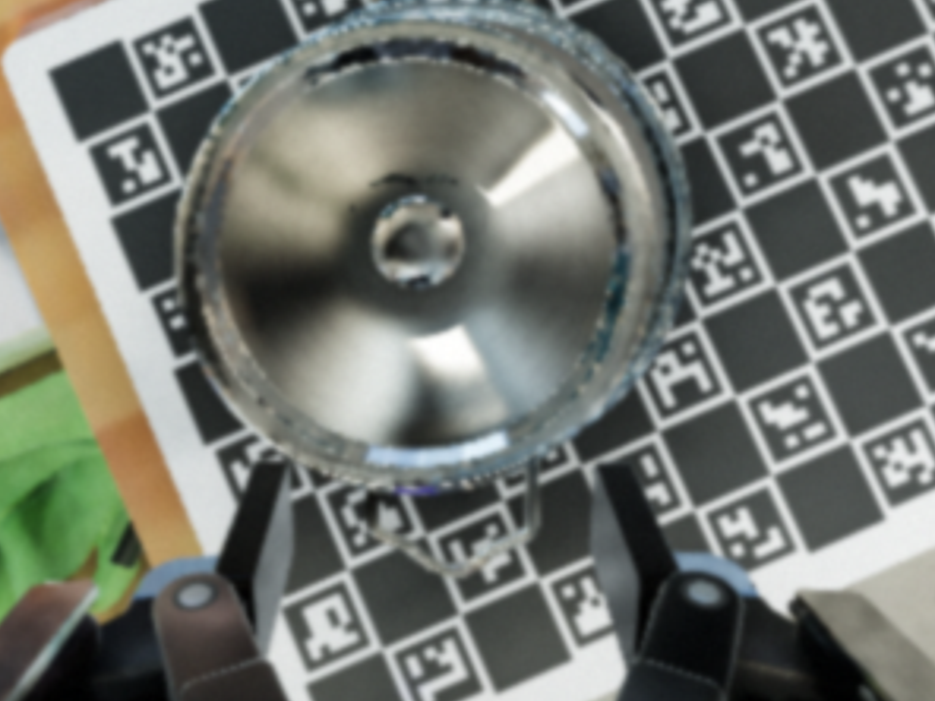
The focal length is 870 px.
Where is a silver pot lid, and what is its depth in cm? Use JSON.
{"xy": [484, 301], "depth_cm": 17.6}
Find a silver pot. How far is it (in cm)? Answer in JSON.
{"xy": [617, 83], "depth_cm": 18.4}
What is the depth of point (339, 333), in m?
0.176
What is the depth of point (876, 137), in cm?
20.9
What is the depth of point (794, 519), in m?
0.204
